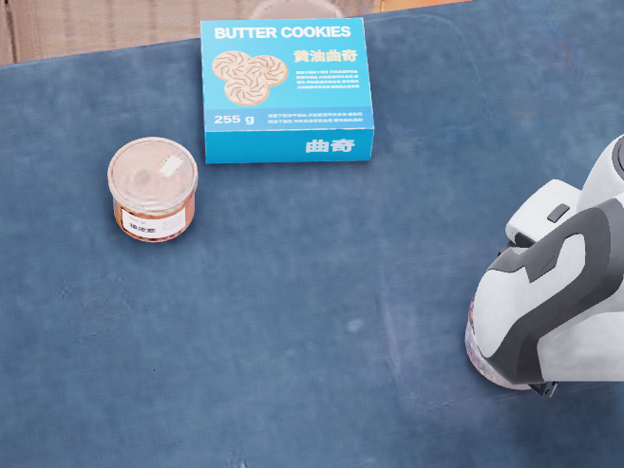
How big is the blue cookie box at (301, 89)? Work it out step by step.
Physical span ≈ 16.2 cm
Edges: (202, 92), (370, 88)
Span in pixels = √((370 − 202)² + (92 − 88)²) = 168 px
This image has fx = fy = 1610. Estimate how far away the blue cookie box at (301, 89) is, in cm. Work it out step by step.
Distance from the camera = focal length × physical span ÷ span in pixels = 1610 × 16.2 ÷ 168 = 155.2 cm
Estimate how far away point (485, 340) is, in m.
1.16
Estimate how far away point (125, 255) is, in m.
1.51
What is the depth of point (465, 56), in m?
1.67
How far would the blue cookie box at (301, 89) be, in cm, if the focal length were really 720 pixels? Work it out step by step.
Distance from the camera = focal length × physical span ÷ span in pixels = 720 × 16.2 ÷ 168 = 69.4 cm
